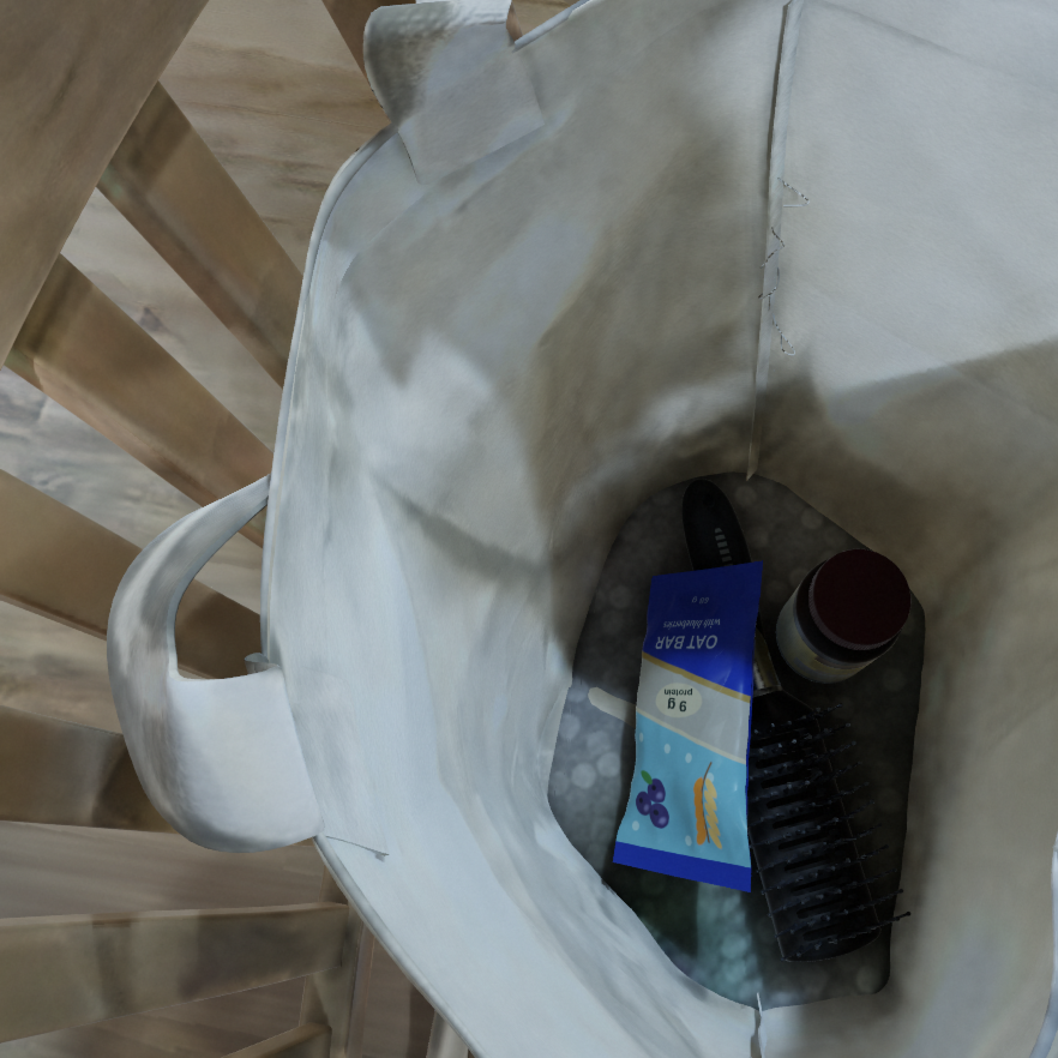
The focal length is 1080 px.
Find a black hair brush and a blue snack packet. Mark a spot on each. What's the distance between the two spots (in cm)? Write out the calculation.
Black hair brush: pixel (787, 708), depth ~ 49.8 cm
Blue snack packet: pixel (679, 781), depth ~ 46.9 cm
Gap in the image plane ~ 5.7 cm
Depth gap = 49.8 - 46.9 = 2.9 cm
Total distance = sqrt(gap in the image plane**2 + depth gap**2) = sqrt(5.7**2 + 2.9**2) = 6.4 cm
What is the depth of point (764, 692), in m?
0.500
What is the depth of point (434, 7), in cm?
23.6
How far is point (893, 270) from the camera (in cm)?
38.2
